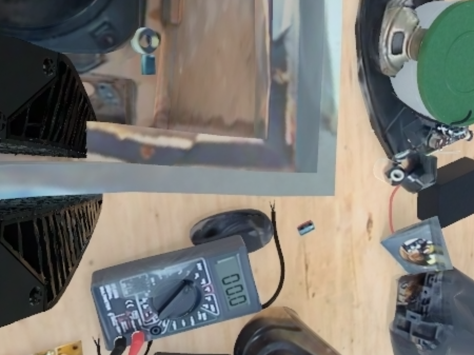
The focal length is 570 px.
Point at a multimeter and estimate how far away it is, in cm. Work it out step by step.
Position in the image: (151, 299)
Edge pixels: (96, 312), (252, 272)
Apparent size = sqrt((252 - 96)**2 + (312 - 272)**2) = 161 px
Actual size ~ 12.2 cm
Depth = focal length * actual size / apparent size = 570 * 12.2 / 161 = 43.2 cm
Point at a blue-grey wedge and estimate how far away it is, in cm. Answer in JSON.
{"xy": [418, 237], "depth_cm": 55.5}
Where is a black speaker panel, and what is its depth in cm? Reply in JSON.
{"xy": [402, 37], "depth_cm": 50.4}
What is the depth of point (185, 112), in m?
0.318
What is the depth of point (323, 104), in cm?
19.9
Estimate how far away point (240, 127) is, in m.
0.258
